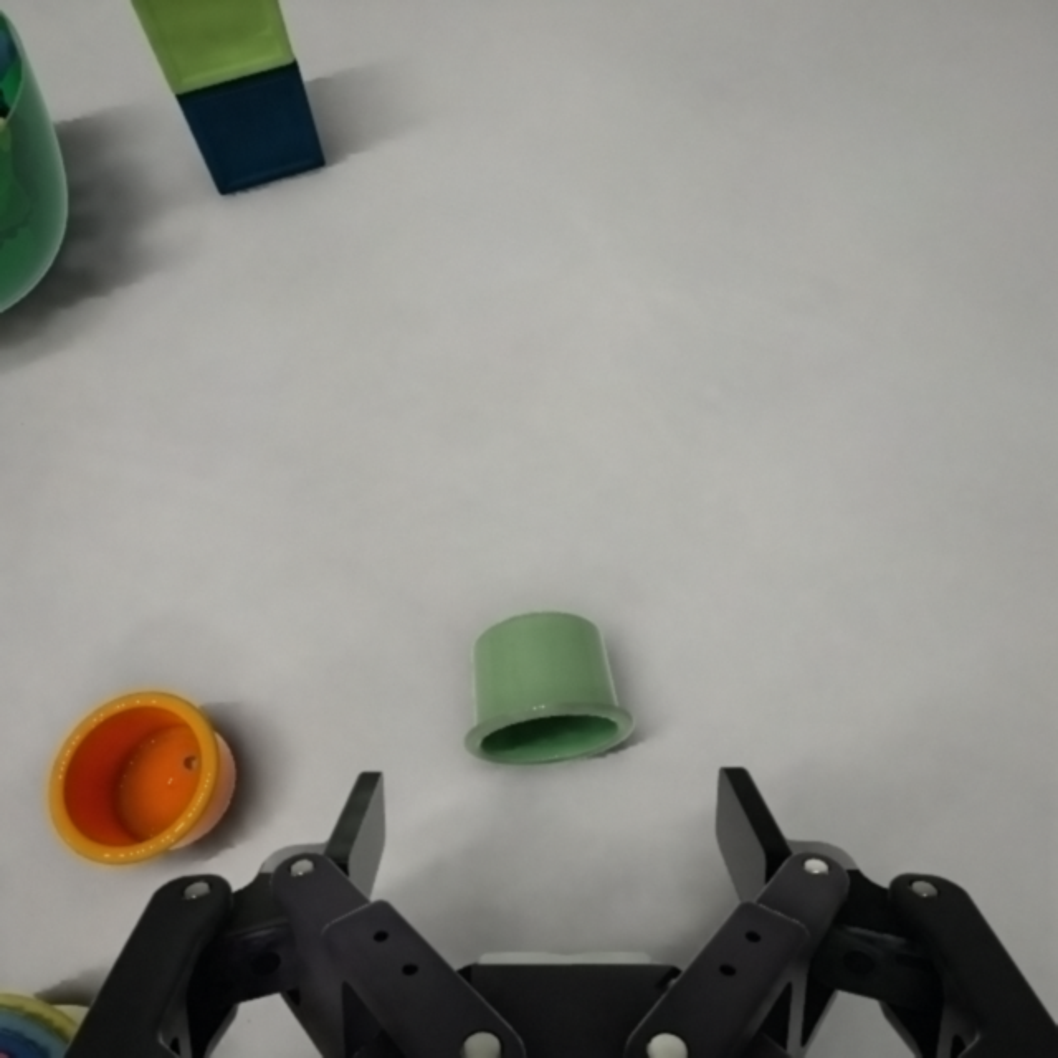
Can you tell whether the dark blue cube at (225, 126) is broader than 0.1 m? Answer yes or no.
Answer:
No.
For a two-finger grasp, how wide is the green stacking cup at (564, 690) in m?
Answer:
0.045
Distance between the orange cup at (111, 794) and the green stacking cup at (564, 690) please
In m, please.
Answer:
0.159
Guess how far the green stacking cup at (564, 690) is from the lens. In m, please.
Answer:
0.229
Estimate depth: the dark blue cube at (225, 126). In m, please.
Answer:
0.347
